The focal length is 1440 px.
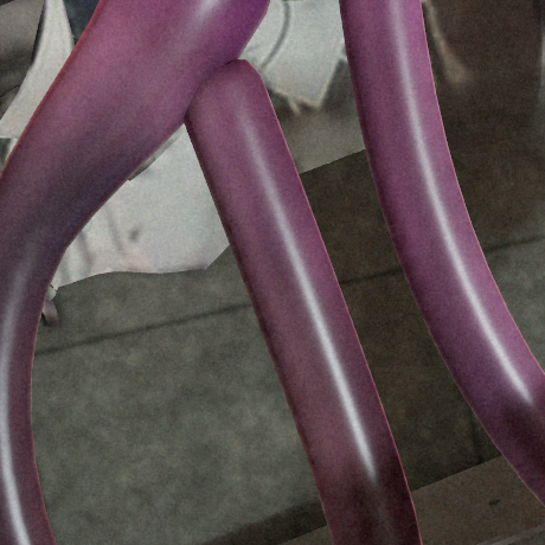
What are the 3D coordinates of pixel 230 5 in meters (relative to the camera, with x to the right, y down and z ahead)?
(-0.002, -0.015, 0.082)

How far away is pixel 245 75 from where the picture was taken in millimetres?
84

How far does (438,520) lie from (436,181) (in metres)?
0.89

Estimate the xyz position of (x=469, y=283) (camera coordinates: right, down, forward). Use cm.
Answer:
(1.1, 0.1, 8.5)

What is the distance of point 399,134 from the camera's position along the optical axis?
3.33 inches

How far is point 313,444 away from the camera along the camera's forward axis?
85 millimetres

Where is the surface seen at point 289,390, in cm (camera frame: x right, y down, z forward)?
(0.1, 0.7, 8.5)

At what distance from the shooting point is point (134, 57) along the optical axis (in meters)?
0.08

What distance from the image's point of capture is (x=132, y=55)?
8.2 centimetres

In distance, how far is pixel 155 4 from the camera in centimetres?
8.2

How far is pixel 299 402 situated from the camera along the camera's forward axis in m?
0.09

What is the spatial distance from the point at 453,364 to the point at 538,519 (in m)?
0.81

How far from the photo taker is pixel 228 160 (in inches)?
3.29

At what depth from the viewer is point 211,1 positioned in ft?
0.27
